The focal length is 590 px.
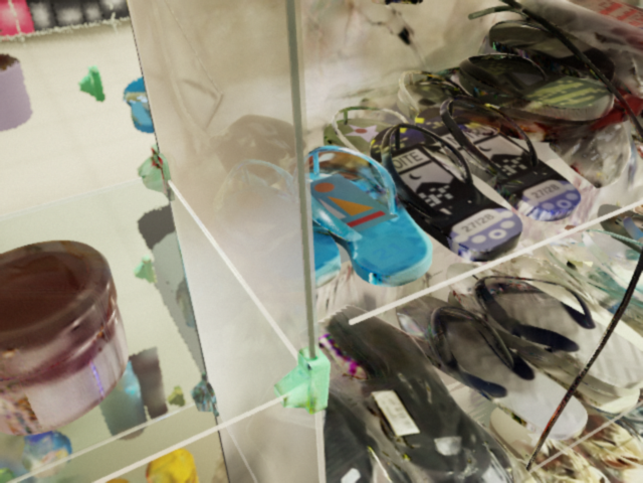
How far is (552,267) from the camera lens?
36.14 inches

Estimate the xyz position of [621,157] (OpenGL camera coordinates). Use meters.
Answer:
(0.250, 0.070, -0.491)

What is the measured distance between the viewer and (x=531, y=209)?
0.450m

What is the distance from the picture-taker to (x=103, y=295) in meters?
0.308

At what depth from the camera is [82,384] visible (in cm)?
30.6

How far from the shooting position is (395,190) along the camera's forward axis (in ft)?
1.454

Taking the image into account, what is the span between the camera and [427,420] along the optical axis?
638 mm

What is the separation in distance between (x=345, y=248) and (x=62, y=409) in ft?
0.698

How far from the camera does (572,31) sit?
1.859 ft

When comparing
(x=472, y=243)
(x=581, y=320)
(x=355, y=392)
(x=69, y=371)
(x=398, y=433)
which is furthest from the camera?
(x=581, y=320)

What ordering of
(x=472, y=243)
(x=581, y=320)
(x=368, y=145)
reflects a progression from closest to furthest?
(x=472, y=243) < (x=368, y=145) < (x=581, y=320)

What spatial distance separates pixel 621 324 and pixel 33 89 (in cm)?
74.8

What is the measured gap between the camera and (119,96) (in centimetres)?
49.9

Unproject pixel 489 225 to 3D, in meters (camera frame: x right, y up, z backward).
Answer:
(0.121, 0.011, -0.422)

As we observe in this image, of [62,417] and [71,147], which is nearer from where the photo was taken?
[62,417]

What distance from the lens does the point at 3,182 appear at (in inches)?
19.17

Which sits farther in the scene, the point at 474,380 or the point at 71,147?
the point at 474,380

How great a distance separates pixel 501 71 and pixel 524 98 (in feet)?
0.206

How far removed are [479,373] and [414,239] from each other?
0.374m

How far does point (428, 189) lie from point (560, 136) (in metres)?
0.133

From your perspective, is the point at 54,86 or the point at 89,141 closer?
the point at 54,86

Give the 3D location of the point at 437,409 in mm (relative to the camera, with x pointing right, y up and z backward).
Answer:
(129, -185, -653)

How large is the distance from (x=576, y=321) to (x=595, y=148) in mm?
337
